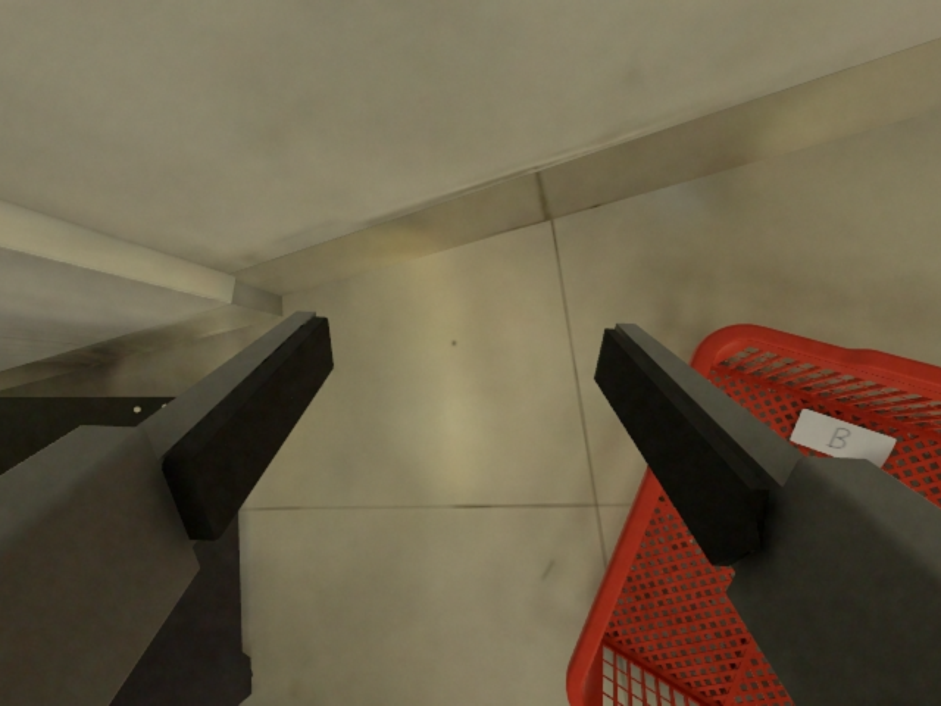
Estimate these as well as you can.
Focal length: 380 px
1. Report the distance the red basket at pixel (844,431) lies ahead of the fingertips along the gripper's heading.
19.5 centimetres
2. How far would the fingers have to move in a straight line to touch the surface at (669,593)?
41.1 centimetres
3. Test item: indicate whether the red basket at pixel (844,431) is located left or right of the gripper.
right
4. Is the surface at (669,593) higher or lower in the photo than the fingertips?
lower
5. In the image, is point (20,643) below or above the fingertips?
below
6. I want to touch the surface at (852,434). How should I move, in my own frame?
33.0 centimetres right; 16.5 centimetres down; 19.2 centimetres forward
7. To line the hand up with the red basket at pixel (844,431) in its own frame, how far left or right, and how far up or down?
32.5 centimetres right; 16.4 centimetres down
